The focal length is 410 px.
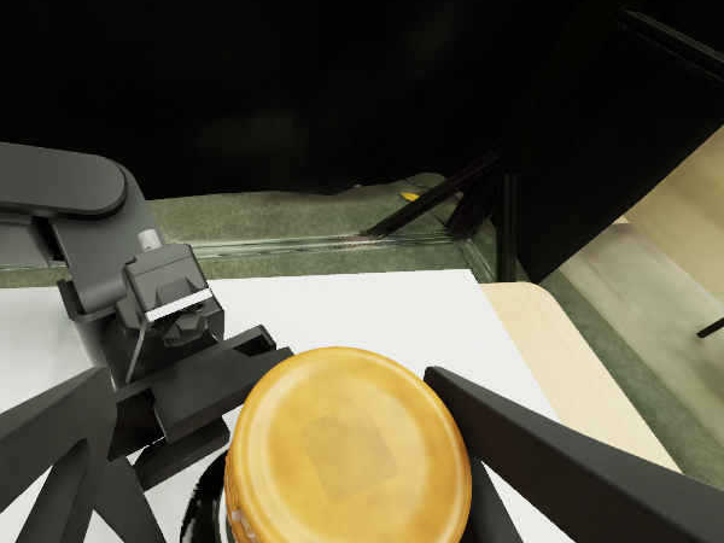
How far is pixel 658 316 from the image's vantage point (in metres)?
1.647

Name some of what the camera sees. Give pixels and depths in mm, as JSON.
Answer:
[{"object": "dark bottle", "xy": [310, 538], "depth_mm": 61}]

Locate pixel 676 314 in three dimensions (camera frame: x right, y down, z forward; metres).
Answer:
(0.977, 0.144, 1.682)

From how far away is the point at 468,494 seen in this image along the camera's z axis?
70 mm

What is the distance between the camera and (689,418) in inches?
54.48

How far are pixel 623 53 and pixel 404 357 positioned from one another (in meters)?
1.237

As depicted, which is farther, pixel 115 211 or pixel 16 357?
pixel 16 357

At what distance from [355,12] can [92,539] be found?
1168 mm

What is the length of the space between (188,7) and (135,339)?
1023 mm

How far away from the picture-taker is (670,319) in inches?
65.18

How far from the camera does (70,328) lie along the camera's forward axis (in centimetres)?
29.1

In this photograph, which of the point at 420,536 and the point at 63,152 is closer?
the point at 420,536

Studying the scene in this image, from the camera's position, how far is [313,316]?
0.380 metres

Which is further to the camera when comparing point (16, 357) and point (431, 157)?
point (431, 157)

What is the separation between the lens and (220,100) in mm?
1108

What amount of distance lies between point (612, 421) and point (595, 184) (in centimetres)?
103.0

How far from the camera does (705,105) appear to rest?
1058 mm

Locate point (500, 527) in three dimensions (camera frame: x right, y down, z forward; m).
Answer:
(0.021, 0.043, 0.076)
